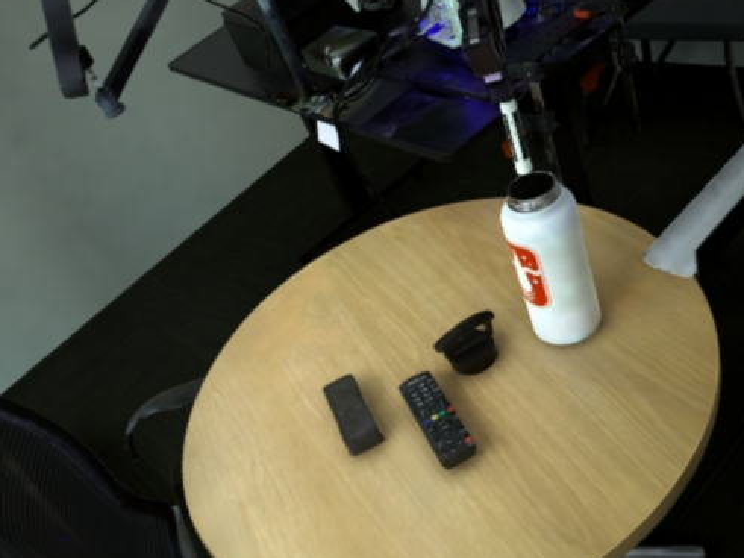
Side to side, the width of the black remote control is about 49 mm.
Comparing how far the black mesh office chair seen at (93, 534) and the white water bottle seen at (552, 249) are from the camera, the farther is the black mesh office chair.
